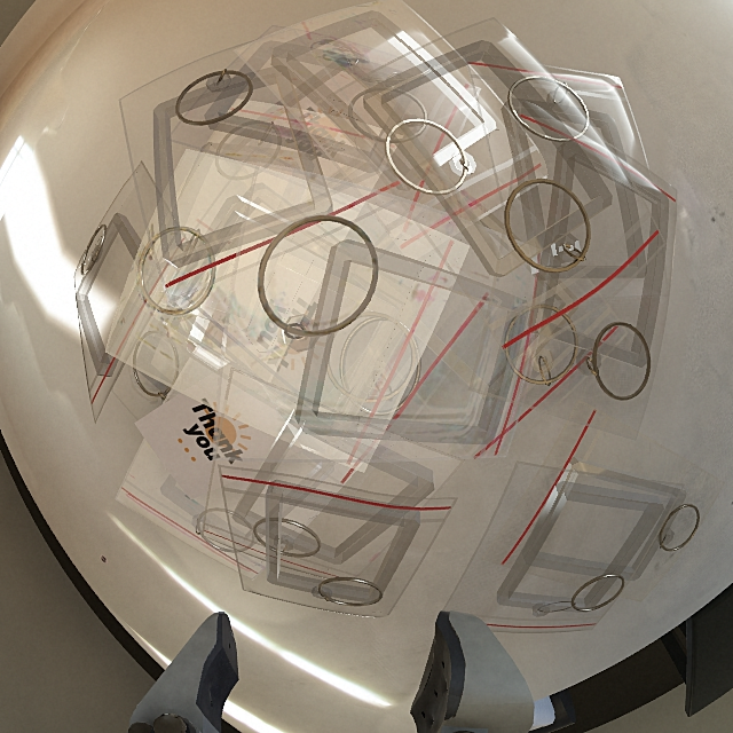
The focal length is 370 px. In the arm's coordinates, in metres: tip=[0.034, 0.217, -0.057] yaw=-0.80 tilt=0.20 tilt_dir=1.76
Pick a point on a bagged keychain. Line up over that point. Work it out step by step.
Bagged keychain: at (361, 575)
Where the gripper would land: (342, 586)
Error right in the image ≈ 0.008 m
Error up in the image ≈ 0.009 m
Image right, in the arm's axes = (cos(yaw), sin(yaw)) = (cos(-0.80), sin(-0.80)) = (0.697, -0.717)
Image up, in the arm's axes = (-sin(yaw), cos(yaw)) = (0.717, 0.697)
Move = error right × image right + error up × image up = 0.008 × (0.697, -0.717) + 0.009 × (0.717, 0.697) = (0.012, 0.001) m
Target = tip + move = (0.034, 0.217) + (0.012, 0.001) = (0.046, 0.218) m
Length of the move = √(0.012² + 0.001²) = 0.012 m
Lined up already (within 0.02 m)? 0.012 < 0.02, so yes
